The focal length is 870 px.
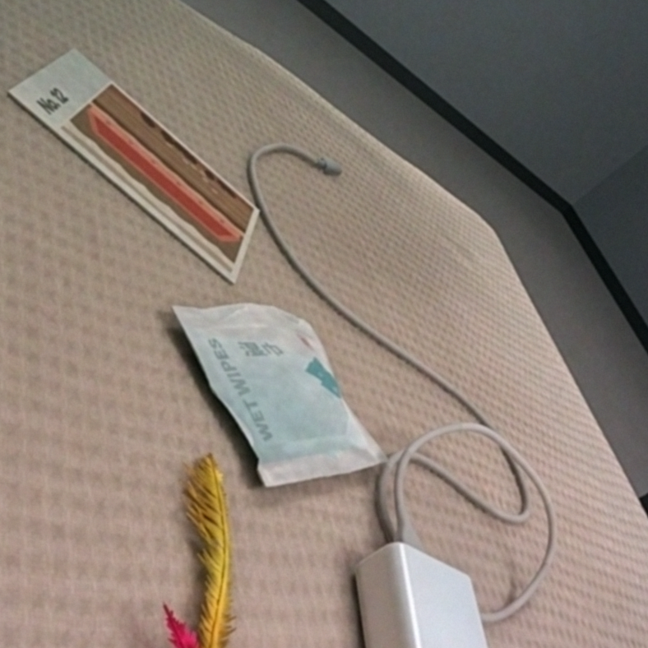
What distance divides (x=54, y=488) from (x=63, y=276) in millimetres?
100

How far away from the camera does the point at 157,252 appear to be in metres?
0.403

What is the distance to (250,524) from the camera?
0.332 metres

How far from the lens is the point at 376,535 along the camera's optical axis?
1.277 feet

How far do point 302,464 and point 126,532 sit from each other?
0.097m

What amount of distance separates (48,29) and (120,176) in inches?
4.25

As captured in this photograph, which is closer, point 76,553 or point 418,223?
point 76,553

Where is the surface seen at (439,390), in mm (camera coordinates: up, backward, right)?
(-41, -540, 72)

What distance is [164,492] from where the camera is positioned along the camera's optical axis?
0.308 meters

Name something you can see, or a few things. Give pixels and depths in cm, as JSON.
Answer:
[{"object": "charging cable", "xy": [531, 474], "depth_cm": 44.5}, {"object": "white power adapter", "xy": [423, 642], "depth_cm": 31.7}, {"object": "illustrated card", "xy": [198, 219], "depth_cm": 44.6}]

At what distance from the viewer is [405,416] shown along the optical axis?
0.483 m

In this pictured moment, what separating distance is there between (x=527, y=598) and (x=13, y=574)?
0.281m

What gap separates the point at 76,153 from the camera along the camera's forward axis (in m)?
0.404

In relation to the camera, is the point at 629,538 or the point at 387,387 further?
the point at 629,538

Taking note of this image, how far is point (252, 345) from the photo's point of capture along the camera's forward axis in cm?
38.5

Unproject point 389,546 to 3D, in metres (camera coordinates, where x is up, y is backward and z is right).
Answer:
(-0.089, -0.347, 0.026)

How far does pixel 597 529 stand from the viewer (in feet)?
1.926

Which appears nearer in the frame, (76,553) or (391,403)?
(76,553)
